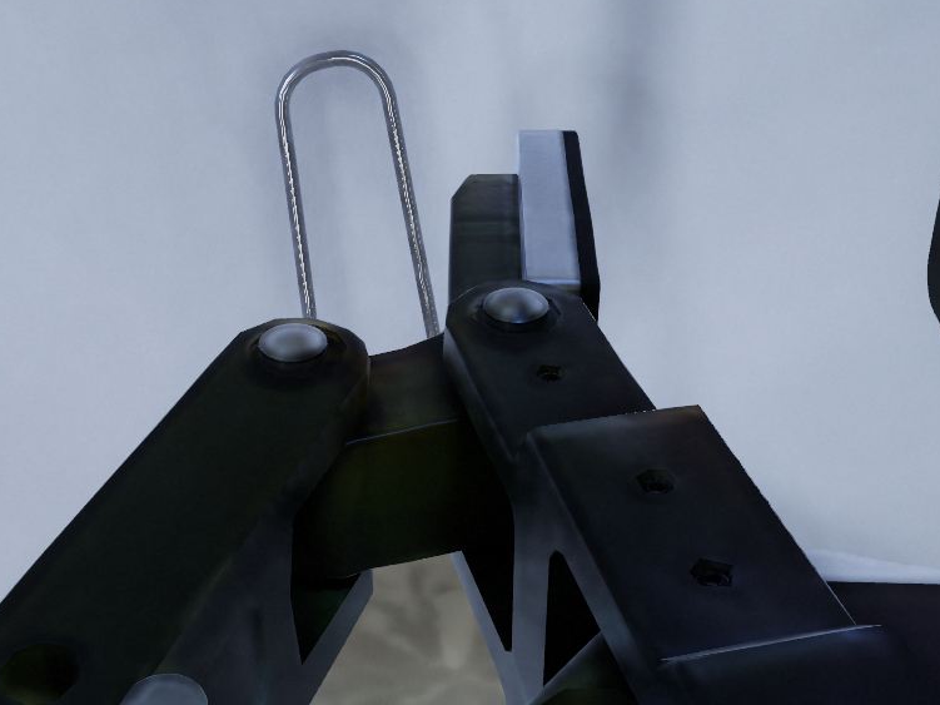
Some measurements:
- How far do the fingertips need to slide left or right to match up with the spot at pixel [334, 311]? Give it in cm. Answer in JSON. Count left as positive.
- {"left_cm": 5.1}
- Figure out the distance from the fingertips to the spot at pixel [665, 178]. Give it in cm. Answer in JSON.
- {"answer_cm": 7.0}
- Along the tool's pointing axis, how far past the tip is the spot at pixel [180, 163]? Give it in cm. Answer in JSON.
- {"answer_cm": 6.2}
